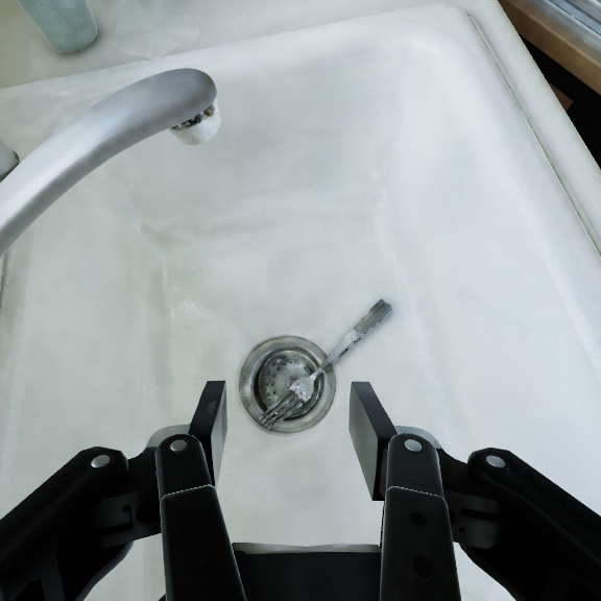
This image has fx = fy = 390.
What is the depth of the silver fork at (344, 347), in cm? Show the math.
Actual size ≈ 20.2 cm
Opposite edges: (268, 424), (389, 303)
Size in the image = √((389 - 268)² + (424 - 303)²) = 171 px
Distance = focal length · actual size / size in the image = 390 · 20.2 / 171 = 46.1 cm
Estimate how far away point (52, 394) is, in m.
0.326
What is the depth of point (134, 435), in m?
0.425
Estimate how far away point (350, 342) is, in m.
0.458
